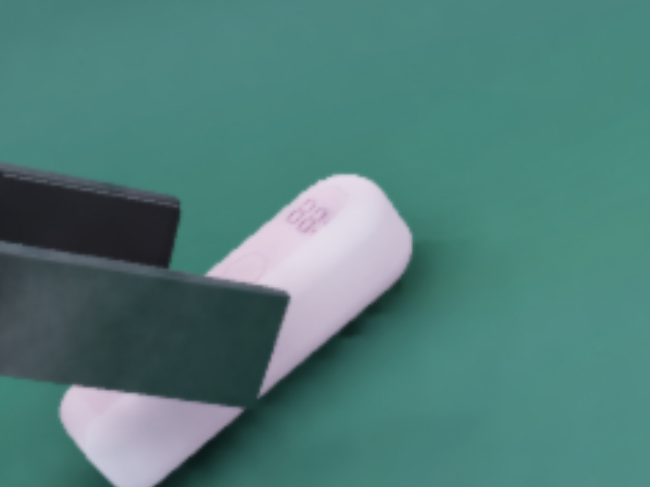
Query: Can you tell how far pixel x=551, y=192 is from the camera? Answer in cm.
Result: About 102.8 cm.
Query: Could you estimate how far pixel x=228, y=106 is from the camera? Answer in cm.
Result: About 113.3 cm.
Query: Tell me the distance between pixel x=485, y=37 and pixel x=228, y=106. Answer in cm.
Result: About 8.1 cm.
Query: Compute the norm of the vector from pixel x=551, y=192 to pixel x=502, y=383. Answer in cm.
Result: About 6.5 cm.
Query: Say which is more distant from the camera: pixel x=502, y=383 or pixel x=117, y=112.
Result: Pixel x=117, y=112.
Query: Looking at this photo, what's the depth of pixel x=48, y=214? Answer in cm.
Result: About 102.7 cm.
